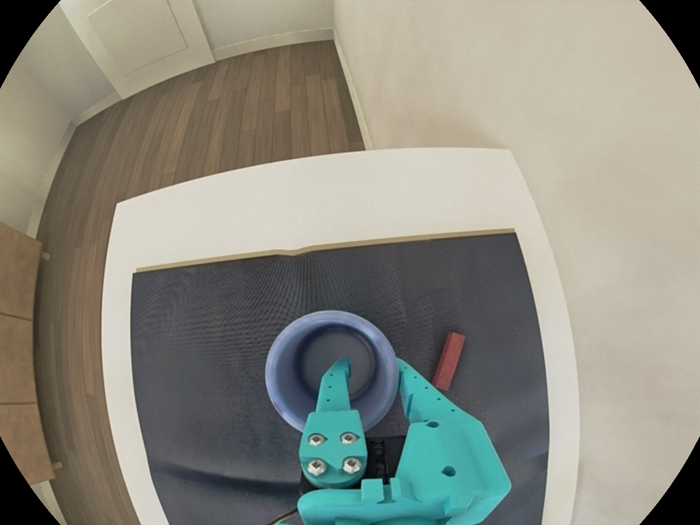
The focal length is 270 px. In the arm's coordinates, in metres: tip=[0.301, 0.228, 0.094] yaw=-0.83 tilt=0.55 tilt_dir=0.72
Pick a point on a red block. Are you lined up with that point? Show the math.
Red block: at (450, 357)
Where the gripper would land: (359, 356)
Offset right in the picture ~ 0.070 m
Offset up in the picture ~ -0.005 m
Picture right, in the arm's axes = (cos(yaw), sin(yaw)) = (cos(-0.83), sin(-0.83)) = (0.675, -0.738)
Picture up, in the arm's axes = (-sin(yaw), cos(yaw)) = (0.738, 0.675)
Move = offset right * picture right + offset up * picture up = 0.070 * (0.675, -0.738) + (-0.005) * (0.738, 0.675) = (0.044, -0.055) m
Target = tip + move = (0.301, 0.228) + (0.044, -0.055) = (0.345, 0.173) m
Distance to move = sqrt(0.044**2 + (-0.055)**2) = 0.070 m
Lined up (within 0.02 m)? 0.070 >= 0.02, so no
